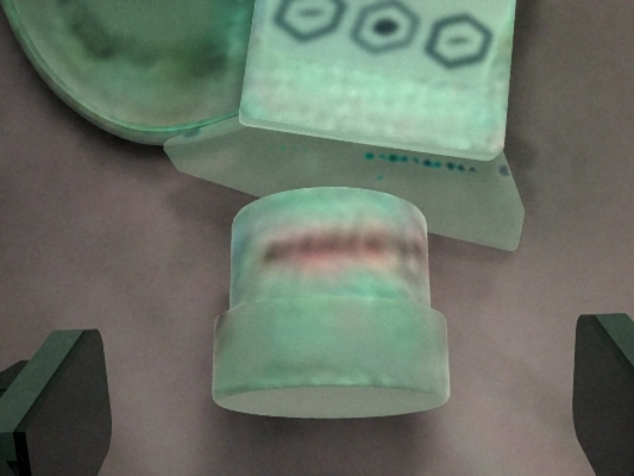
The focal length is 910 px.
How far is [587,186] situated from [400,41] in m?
0.07

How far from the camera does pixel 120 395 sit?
0.24 meters

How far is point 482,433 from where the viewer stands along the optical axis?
0.24 metres

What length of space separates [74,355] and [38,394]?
0.042ft

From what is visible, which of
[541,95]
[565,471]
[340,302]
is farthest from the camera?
[541,95]

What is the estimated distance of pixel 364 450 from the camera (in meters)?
0.24

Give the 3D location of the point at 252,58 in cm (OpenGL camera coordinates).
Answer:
(-1.7, 4.7, -23.7)

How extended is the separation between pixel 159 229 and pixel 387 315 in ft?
0.28

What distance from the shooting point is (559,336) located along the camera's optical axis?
24.4 cm

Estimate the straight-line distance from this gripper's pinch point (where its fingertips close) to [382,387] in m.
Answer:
0.04

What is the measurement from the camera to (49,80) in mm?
253

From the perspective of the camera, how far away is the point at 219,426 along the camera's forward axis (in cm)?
24.1

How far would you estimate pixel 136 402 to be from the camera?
242 mm

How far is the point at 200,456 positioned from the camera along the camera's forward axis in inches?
9.41

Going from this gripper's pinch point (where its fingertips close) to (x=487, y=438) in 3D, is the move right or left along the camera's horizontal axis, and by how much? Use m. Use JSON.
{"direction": "right", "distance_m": 0.041}

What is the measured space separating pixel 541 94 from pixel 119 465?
155mm

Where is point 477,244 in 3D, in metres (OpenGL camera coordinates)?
(0.044, -0.002, -0.250)

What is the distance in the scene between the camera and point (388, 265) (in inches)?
7.94

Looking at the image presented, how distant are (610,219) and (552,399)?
0.05 m

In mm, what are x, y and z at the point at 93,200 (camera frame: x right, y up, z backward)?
(-63, 11, -255)

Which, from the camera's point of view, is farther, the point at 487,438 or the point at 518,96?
the point at 518,96

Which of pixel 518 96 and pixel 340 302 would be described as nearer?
pixel 340 302

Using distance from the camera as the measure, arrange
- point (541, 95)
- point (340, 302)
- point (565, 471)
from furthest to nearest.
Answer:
point (541, 95) → point (565, 471) → point (340, 302)

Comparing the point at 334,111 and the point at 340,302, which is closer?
the point at 340,302

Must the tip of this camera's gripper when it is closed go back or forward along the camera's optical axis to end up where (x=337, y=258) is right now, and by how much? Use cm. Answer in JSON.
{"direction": "forward", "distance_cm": 4.6}

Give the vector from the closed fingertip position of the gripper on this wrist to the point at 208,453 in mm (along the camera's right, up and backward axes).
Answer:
(-32, -35, -86)

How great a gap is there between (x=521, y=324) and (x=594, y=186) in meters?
0.04
